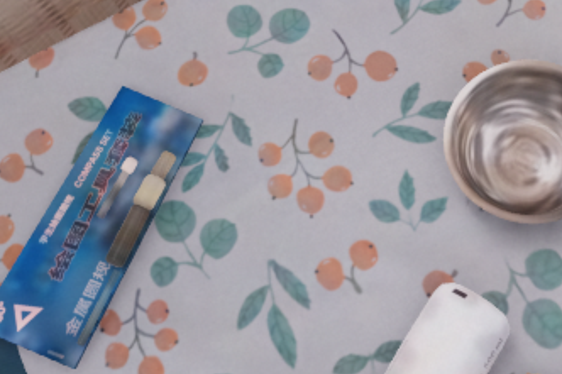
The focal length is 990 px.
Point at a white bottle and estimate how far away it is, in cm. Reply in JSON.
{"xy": [446, 352], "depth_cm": 66.4}
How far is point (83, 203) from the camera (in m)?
0.79
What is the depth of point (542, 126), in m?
0.79
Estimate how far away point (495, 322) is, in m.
0.68
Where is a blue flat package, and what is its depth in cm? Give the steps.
Pixel: (80, 275)
Endpoints: (25, 348), (155, 99)
Size in the image = √((155 − 25)² + (348 − 99)²) = 281 px
Real size ≈ 21.4 cm
Depth = focal length × real size ÷ size in the image = 990 × 21.4 ÷ 281 = 75.4 cm
